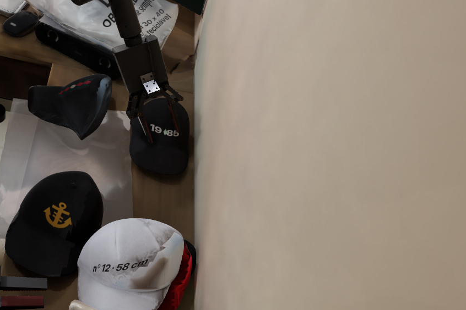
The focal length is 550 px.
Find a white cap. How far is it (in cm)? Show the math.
Position in the image: (120, 257)
Opposite edges: (84, 244), (170, 285)
Size in the image = √((170 - 84)² + (285 - 244)²) = 95 px
Physical size ≈ 17.8 cm
Distance from the camera = focal length · physical size / size in the image = 550 · 17.8 / 95 = 103.1 cm
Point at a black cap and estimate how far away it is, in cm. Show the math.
Position in the image: (53, 219)
Opposite edges: (30, 270), (84, 172)
Size in the image = √((84 - 30)² + (270 - 172)²) = 112 px
Physical size ≈ 22.6 cm
Distance from the camera = focal length · physical size / size in the image = 550 · 22.6 / 112 = 111.0 cm
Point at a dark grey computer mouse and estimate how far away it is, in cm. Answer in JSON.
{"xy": [26, 18], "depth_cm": 146.1}
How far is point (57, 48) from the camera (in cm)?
145.1
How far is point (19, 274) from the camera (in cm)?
105.4
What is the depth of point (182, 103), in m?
1.48
